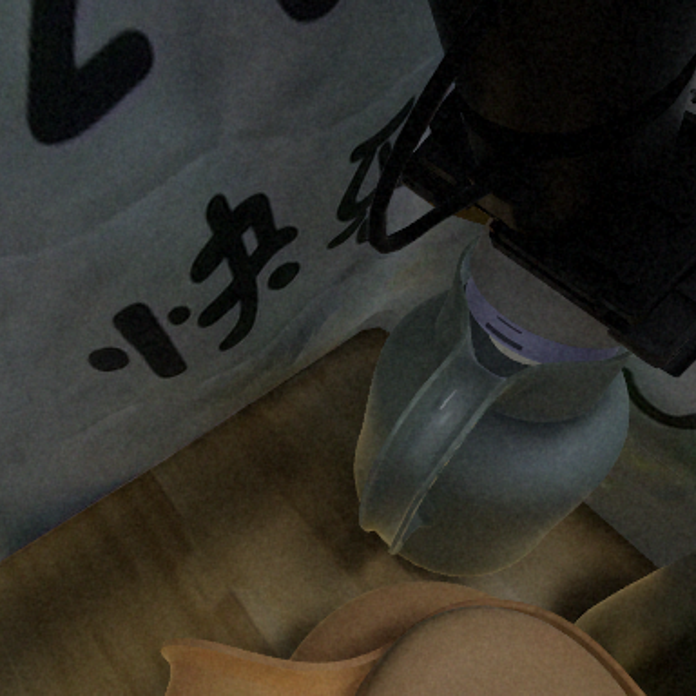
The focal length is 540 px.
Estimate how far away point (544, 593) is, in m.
0.405
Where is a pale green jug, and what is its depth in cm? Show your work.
Position in the image: (441, 483)
Opposite edges: (380, 353), (579, 505)
Apparent size = sqrt((579 - 380)**2 + (505 - 353)**2) = 250 px
Actual size ~ 13.8 cm
Depth = focal length * actual size / apparent size = 540 * 13.8 / 250 = 29.8 cm
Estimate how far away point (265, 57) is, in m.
0.214
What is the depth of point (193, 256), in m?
0.271
